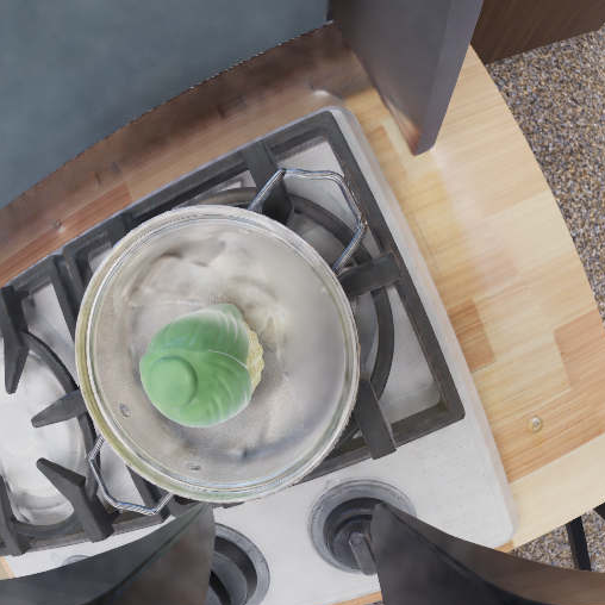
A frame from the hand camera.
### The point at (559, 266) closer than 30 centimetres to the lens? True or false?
True

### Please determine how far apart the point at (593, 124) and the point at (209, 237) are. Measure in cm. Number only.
80.7

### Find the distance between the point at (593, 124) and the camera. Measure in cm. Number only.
66.7

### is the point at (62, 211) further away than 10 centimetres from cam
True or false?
True

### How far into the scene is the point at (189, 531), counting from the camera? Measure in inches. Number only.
3.2

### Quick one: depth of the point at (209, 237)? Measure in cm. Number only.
16.7

